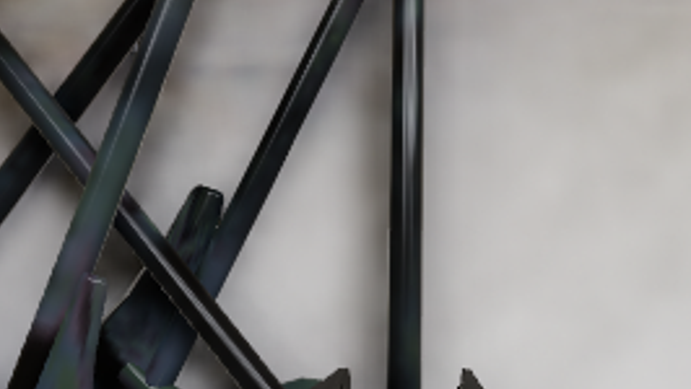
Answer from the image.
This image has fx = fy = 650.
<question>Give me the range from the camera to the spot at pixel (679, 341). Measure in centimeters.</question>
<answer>13.4 cm</answer>
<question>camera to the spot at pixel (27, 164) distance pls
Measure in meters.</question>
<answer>0.175 m</answer>
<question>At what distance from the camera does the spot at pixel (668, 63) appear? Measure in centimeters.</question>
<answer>15.1 cm</answer>
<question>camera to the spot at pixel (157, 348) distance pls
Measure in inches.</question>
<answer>6.2 in</answer>
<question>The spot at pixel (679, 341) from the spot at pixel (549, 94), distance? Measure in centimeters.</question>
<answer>6.7 cm</answer>
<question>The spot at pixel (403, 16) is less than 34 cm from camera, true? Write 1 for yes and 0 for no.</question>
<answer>1</answer>
